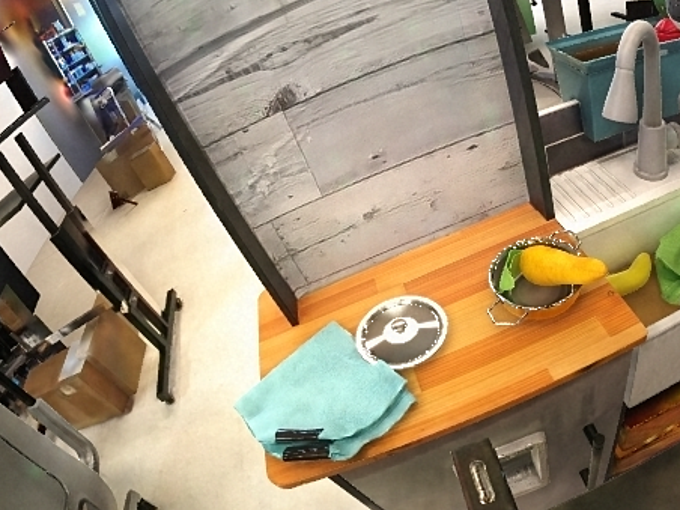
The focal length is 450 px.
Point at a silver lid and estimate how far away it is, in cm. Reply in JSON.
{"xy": [408, 321], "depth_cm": 48.1}
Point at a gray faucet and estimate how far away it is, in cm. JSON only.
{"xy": [626, 53], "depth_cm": 37.5}
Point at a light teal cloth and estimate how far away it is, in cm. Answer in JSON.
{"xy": [303, 391], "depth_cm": 45.0}
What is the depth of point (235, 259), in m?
1.772
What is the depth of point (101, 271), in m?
1.204
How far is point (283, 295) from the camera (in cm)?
52.3
